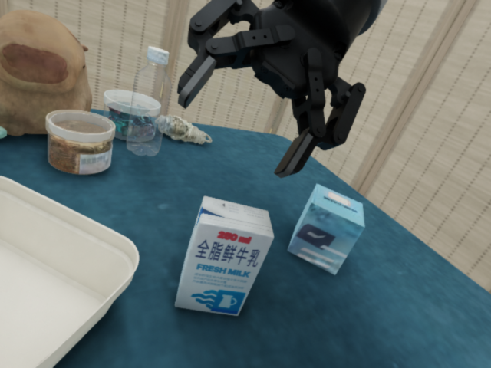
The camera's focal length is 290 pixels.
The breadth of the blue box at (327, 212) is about 0.080m.
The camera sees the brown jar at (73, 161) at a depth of 0.387m.
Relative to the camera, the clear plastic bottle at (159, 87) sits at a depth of 0.451m.
